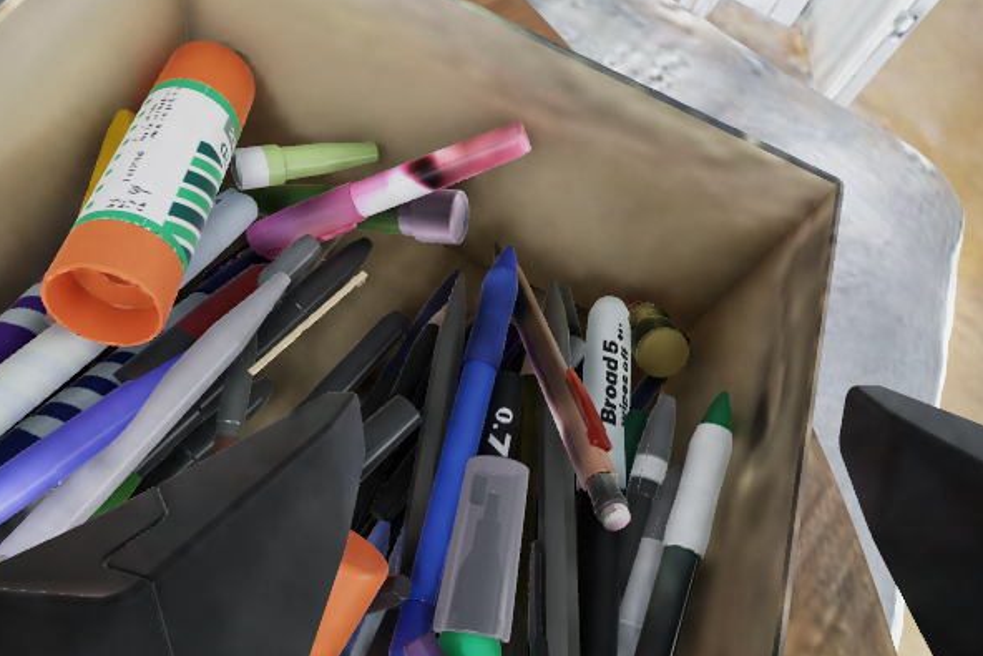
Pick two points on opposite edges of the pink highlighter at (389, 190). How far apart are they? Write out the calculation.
Real span ≈ 9.1 cm
Edges: (250, 246), (526, 136)
Span in pixels = √((526 − 250)² + (246 − 136)²) = 297 px
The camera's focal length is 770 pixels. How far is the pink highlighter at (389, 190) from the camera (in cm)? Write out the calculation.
Depth = focal length × real span / span in pixels = 770 × 9.1 / 297 = 23.6 cm
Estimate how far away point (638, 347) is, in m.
0.24
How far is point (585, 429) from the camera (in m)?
0.19
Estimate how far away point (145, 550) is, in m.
0.07
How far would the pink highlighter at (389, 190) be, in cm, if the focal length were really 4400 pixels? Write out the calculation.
Depth = focal length × real span / span in pixels = 4400 × 9.1 / 297 = 134.8 cm
